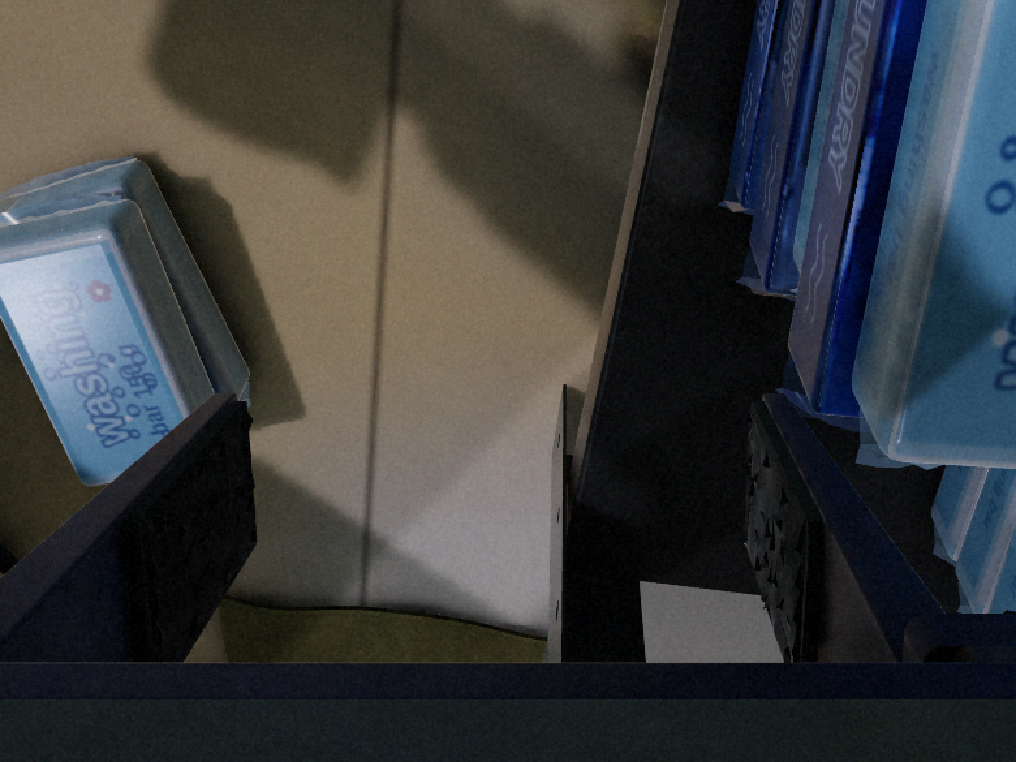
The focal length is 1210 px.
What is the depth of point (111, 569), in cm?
14.4
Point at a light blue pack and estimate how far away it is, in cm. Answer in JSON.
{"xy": [87, 311], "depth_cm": 40.6}
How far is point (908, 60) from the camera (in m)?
0.205
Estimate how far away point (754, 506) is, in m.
0.191
